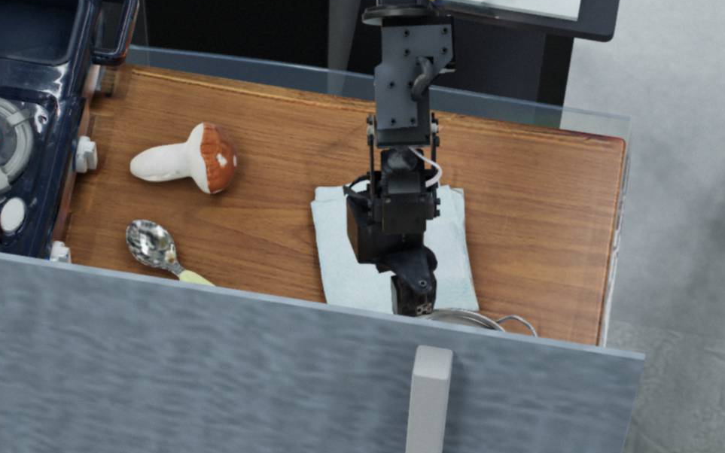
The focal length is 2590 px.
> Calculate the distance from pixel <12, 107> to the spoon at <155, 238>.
0.14 metres.
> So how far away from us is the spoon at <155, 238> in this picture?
1.89 metres.
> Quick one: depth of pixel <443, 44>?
1.66 metres.
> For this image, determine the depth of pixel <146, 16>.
2.34 metres.
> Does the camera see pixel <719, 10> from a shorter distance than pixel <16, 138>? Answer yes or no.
No.
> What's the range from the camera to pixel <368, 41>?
2.61 metres.
